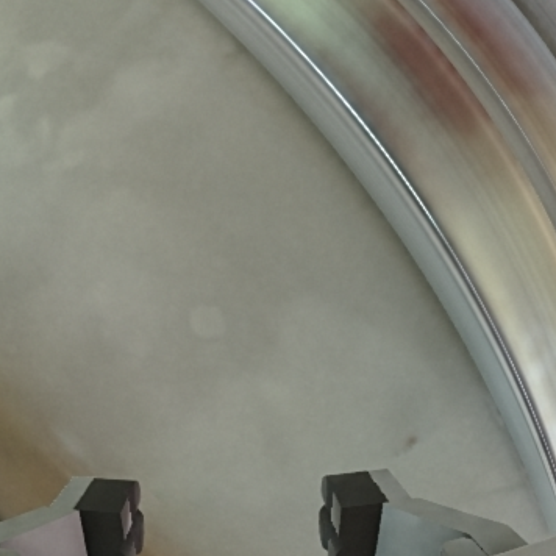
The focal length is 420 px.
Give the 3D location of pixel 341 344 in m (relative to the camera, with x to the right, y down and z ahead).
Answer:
(0.031, 0.032, 0.202)

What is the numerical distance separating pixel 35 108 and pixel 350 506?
0.714 feet

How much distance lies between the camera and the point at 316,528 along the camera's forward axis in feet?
0.708

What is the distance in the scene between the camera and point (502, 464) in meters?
0.217

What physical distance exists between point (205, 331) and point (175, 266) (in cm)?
3.4

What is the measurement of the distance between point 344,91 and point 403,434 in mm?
171

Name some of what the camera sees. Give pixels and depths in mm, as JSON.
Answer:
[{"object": "steel tube", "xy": [516, 270], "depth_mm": 148}]

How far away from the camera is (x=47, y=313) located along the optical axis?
0.192 metres

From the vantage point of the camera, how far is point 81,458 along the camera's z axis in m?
0.203

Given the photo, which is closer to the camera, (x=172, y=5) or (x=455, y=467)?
(x=172, y=5)

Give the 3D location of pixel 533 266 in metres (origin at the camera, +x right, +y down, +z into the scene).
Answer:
(0.103, -0.006, 0.149)

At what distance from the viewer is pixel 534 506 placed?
22.5 centimetres

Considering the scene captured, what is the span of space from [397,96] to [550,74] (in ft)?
0.344

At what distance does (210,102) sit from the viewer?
0.184m

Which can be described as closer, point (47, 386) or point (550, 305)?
point (550, 305)

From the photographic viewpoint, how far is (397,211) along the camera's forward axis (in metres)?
0.171

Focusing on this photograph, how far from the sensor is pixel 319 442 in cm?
20.8

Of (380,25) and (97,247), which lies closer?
(380,25)
